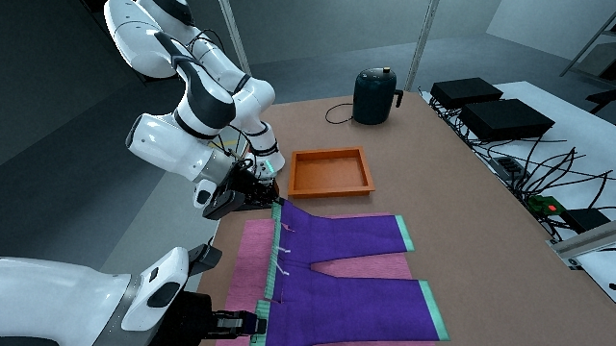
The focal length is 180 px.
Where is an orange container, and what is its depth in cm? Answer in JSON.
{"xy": [331, 181], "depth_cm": 84.8}
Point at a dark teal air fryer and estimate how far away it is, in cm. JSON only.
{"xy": [371, 83], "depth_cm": 93.1}
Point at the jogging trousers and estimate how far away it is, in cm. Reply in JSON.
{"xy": [391, 315], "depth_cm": 44.6}
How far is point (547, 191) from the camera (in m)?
0.710
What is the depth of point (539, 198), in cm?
66.1
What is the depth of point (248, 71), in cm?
118.9
